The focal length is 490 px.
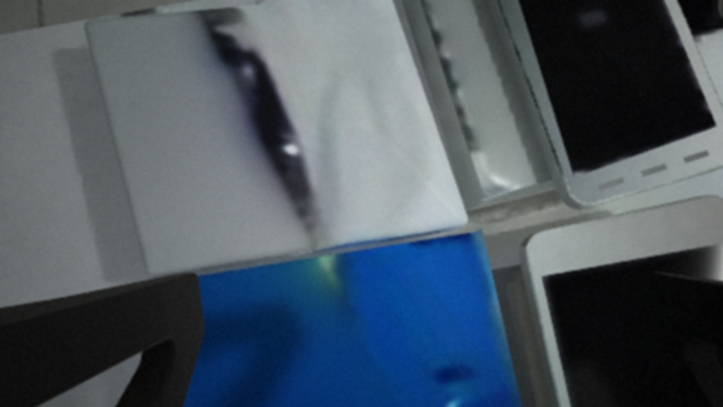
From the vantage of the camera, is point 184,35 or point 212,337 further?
point 184,35

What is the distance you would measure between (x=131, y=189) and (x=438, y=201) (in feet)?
0.389

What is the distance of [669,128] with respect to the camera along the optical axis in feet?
0.598

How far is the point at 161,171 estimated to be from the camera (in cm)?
19.2

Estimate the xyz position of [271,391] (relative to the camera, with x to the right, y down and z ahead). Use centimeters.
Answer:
(-3.2, 6.8, 17.7)

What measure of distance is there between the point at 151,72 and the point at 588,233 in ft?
0.598

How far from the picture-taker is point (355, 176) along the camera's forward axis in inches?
7.52

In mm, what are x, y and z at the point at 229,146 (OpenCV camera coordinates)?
(-52, -23, 194)

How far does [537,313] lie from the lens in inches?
6.95

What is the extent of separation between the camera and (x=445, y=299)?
0.595 ft

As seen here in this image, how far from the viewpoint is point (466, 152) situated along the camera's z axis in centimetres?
19.5

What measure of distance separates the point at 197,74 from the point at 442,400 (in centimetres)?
15.8

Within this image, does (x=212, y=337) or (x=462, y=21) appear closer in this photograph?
(x=212, y=337)

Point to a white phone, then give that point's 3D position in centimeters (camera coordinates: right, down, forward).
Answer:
(663,119), at (11.4, -3.2, 18.3)

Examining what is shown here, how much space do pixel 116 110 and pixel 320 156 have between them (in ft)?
0.276

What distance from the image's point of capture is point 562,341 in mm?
174

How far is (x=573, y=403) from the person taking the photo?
17.0 centimetres
